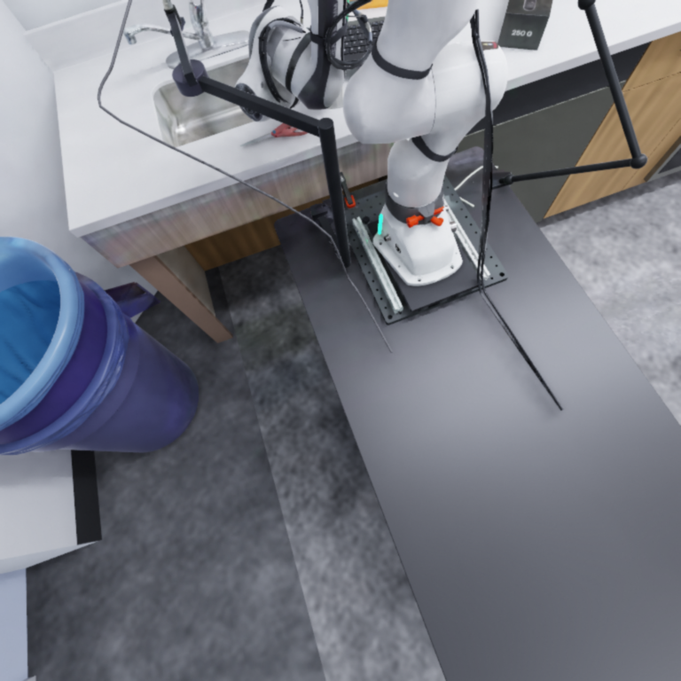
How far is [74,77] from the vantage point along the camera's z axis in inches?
43.22

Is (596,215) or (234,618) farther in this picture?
(596,215)

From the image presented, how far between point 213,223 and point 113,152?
11.43 inches

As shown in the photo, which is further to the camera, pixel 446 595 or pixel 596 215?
pixel 596 215

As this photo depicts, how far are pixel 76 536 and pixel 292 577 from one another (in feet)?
2.58

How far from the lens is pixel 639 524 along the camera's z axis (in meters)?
0.69

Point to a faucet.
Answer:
(201, 20)

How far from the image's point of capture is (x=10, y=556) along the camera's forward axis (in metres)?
1.10

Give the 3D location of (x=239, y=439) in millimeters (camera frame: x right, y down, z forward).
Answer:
(-412, 405, 1543)

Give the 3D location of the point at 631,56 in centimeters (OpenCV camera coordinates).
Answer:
(78.8, -76.9, 101.9)

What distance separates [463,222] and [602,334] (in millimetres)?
402

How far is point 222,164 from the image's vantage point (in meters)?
0.92

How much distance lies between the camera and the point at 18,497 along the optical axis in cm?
118.9

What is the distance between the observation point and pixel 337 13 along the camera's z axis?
0.57 meters

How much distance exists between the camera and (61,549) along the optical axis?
4.296ft

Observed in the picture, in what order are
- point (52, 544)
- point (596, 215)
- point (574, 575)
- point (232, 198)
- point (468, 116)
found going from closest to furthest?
1. point (468, 116)
2. point (574, 575)
3. point (232, 198)
4. point (52, 544)
5. point (596, 215)

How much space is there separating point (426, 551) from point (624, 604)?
0.34m

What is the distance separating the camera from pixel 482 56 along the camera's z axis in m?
0.53
